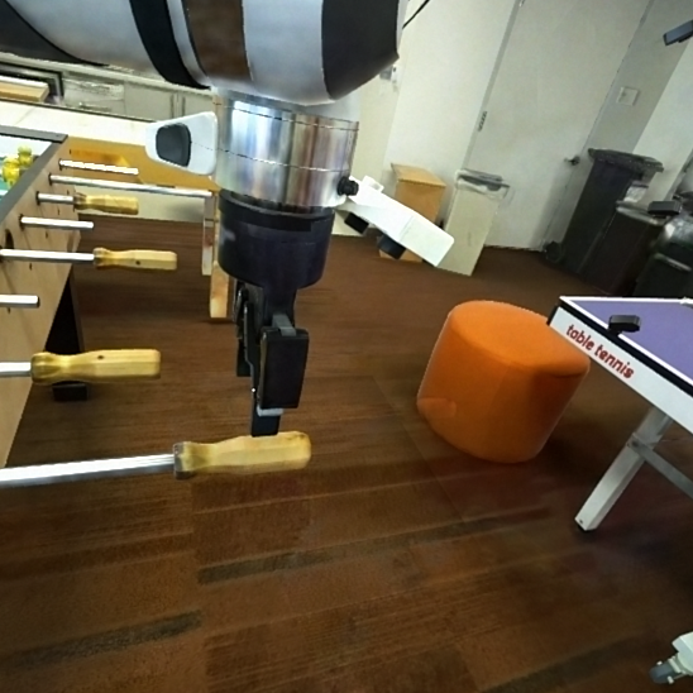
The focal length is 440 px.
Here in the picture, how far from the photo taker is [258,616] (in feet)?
3.442

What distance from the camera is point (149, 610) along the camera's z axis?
1005 millimetres

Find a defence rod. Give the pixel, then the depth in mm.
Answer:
(77, 366), 450 mm

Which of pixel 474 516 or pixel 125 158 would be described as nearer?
pixel 474 516

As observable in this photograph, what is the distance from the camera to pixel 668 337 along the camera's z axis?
110.9 centimetres

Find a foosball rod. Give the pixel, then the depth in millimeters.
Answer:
(259, 459), 397 millimeters

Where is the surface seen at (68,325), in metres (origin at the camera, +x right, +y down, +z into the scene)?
(-0.901, -0.065, 1.392)

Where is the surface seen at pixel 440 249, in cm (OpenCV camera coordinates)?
(5.9, -6.1, 28.7)

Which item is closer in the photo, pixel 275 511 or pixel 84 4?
pixel 84 4

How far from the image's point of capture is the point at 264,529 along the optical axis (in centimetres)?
125.6

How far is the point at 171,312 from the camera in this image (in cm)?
216.0

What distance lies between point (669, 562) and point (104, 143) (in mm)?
2451

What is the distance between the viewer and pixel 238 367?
39.1 centimetres

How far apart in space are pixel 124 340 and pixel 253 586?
1.242 m

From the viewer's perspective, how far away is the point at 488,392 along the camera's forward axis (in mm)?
1593

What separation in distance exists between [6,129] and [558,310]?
1519 mm

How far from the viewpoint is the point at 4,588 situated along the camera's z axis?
3.192ft

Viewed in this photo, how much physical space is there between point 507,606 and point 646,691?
0.349m

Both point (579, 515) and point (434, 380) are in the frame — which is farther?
point (434, 380)
